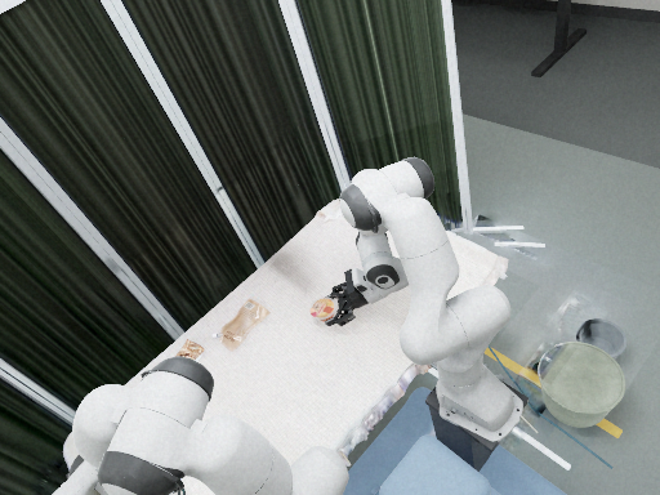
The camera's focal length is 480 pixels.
[INFO] the brown drink pouch near (255, 310) distance from viewpoint: 1.66 m.
[INFO] the spot at (556, 388) depth (from camera): 1.78 m.
[INFO] the pale green cylinder near (579, 400) distance from lens: 1.73 m.
[INFO] the spot at (496, 400) depth beyond the spot at (161, 453): 0.51 m.
[INFO] est. distance the spot at (398, 190) to the spot at (161, 453): 0.66 m.
[INFO] the spot at (398, 190) range from camera: 1.02 m.
[INFO] the spot at (578, 334) distance from lens: 1.99 m.
